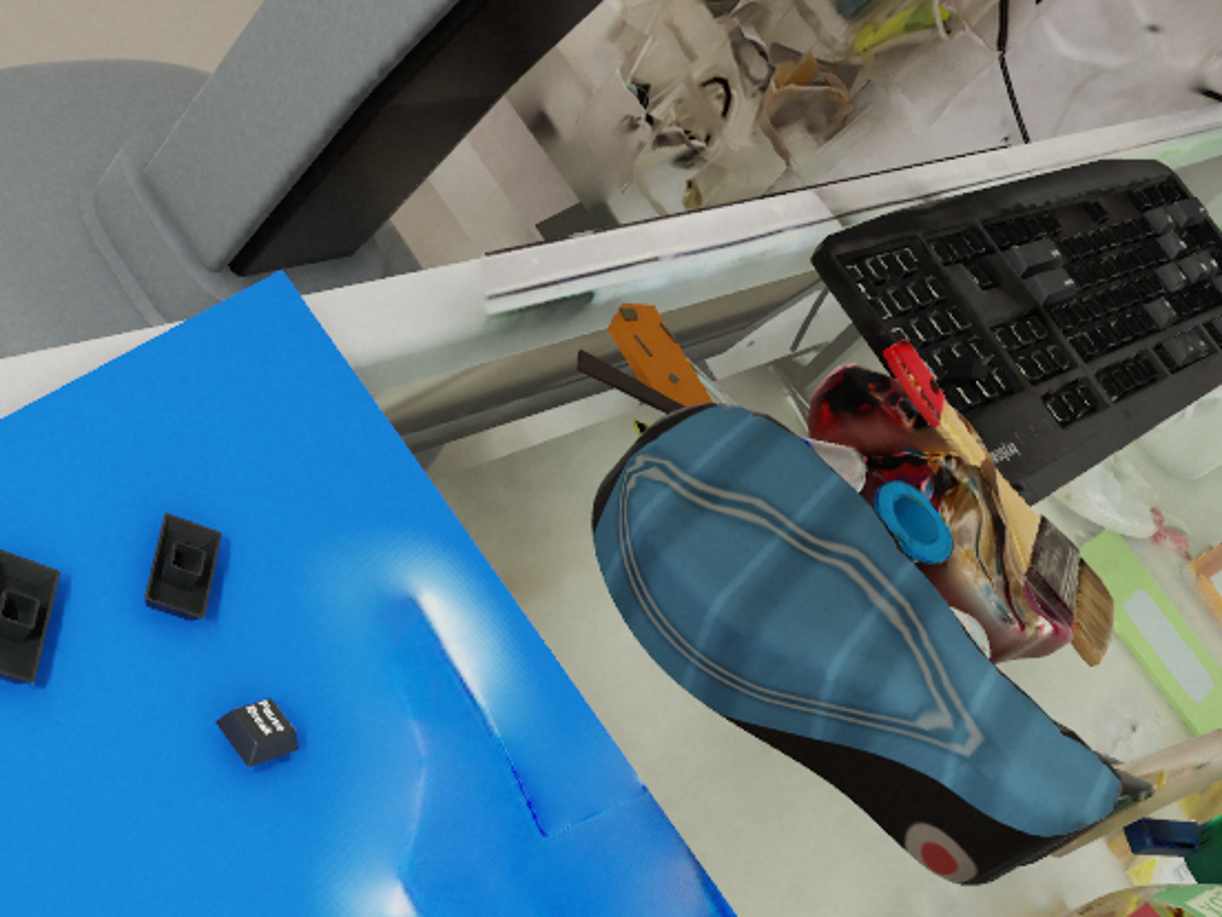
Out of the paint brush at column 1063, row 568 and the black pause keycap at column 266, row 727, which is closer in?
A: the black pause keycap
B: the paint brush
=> A
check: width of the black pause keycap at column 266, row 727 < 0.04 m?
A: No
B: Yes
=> B
